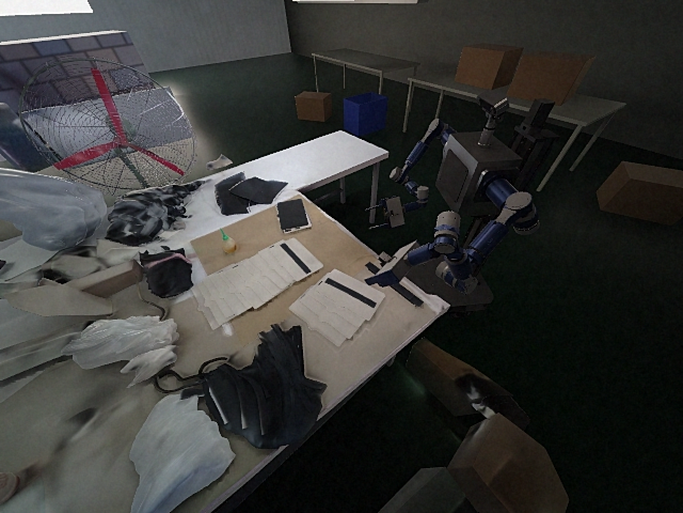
Comparing the white plastic bag at pixel [171, 465] and the dark grey panel at pixel [294, 213], the more distant object is the dark grey panel.
Between the large grey plastic bag at pixel [66, 212] and pixel [147, 198], the one that lies farther from the camera is pixel [147, 198].
A string stretched from the dark grey panel at pixel [294, 213] to the white rectangular panel at pixel [352, 292] would measure twenty-six inches.
The z-distance from the camera to the white rectangular panel at pixel [352, 292] is forty-three inches.
